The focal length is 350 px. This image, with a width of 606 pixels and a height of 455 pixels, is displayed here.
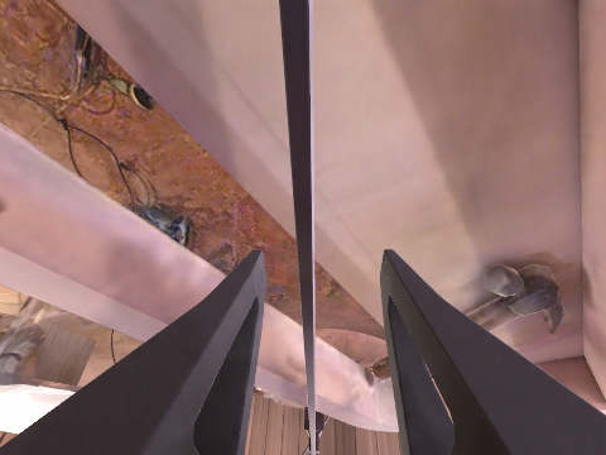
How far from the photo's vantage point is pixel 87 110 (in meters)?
1.222

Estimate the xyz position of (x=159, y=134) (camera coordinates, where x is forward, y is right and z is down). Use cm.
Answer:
(128.2, -51.2, -33.5)

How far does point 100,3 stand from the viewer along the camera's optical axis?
7.15 inches

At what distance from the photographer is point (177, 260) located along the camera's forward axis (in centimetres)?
32.5

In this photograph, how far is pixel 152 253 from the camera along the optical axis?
30.4 centimetres

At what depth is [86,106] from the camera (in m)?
1.211

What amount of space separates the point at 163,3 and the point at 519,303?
38.7 cm

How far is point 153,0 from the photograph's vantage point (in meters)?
0.179

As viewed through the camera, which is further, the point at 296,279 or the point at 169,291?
the point at 296,279

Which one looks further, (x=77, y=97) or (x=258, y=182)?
(x=77, y=97)

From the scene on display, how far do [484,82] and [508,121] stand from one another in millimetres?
37

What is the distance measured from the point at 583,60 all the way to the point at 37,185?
34.7cm

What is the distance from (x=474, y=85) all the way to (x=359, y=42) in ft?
0.247

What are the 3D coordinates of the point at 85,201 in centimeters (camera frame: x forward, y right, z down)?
(27.0, -16.3, -1.9)

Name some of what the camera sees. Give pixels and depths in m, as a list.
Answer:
- long dark metal strip [299, 140]: 0.091 m

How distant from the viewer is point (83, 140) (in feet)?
4.332

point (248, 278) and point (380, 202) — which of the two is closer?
point (248, 278)

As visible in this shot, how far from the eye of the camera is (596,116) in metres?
0.192
